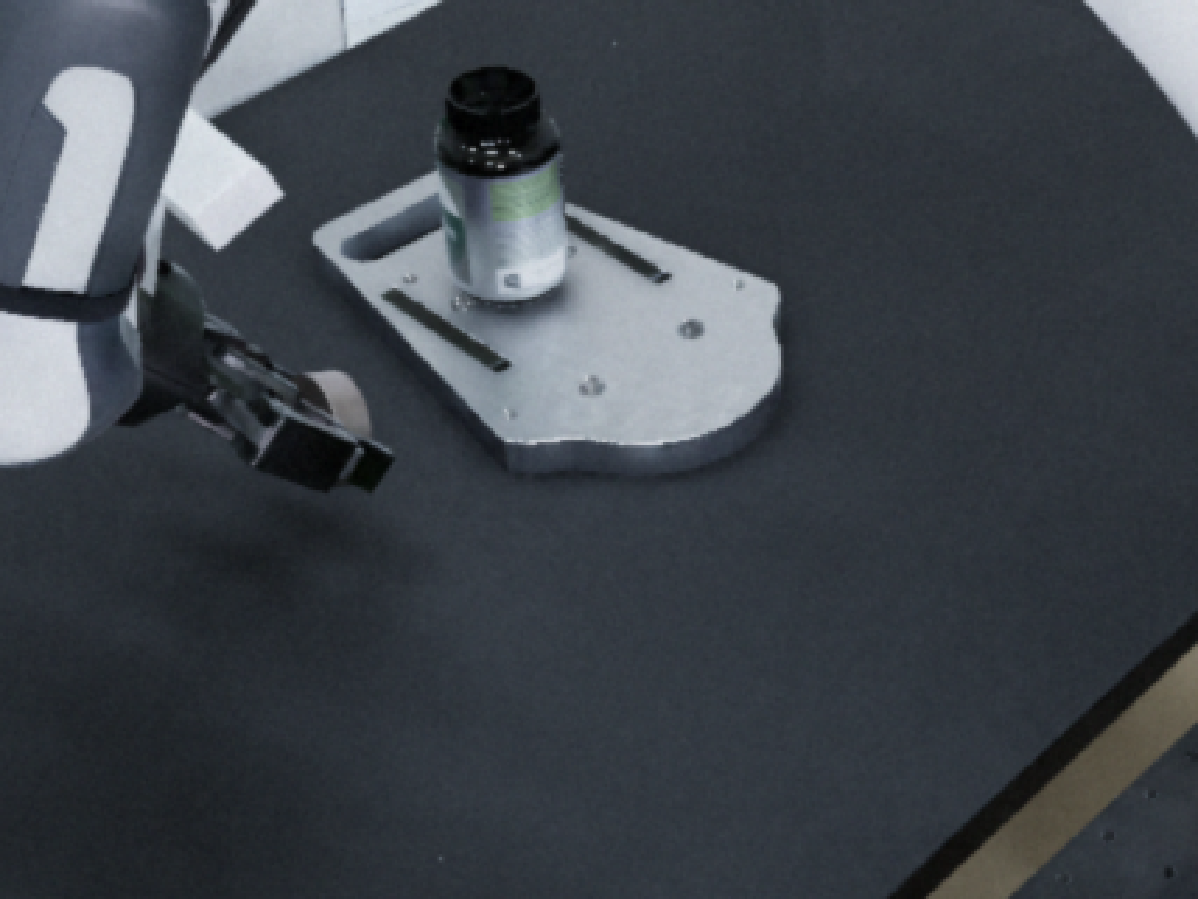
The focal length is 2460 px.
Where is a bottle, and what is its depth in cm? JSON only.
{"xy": [480, 121], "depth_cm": 122.6}
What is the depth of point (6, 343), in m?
0.82
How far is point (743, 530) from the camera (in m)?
1.20
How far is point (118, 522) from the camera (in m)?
1.20
